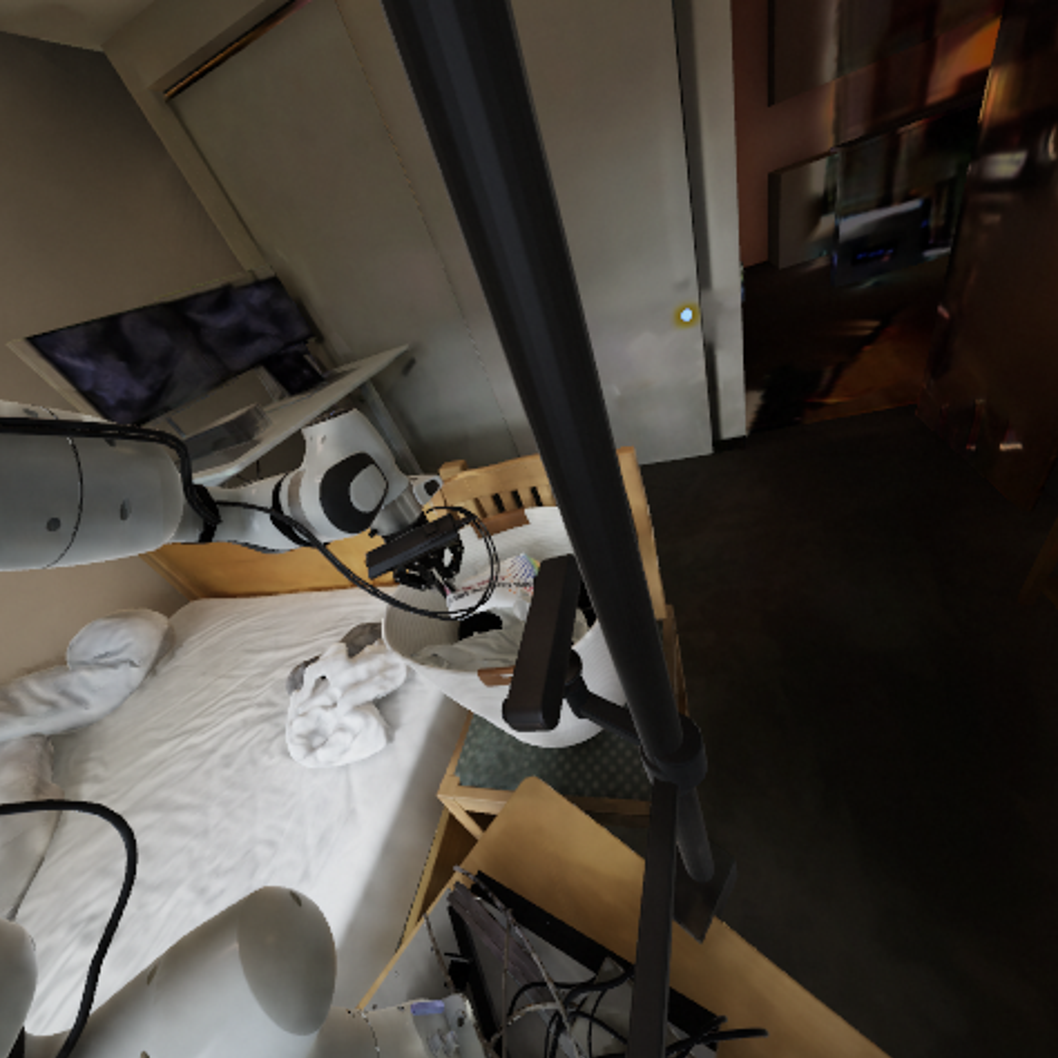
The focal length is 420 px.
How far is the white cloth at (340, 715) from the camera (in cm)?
96.8
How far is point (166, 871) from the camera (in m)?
0.884
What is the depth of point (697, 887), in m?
0.511
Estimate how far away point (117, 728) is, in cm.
128.9
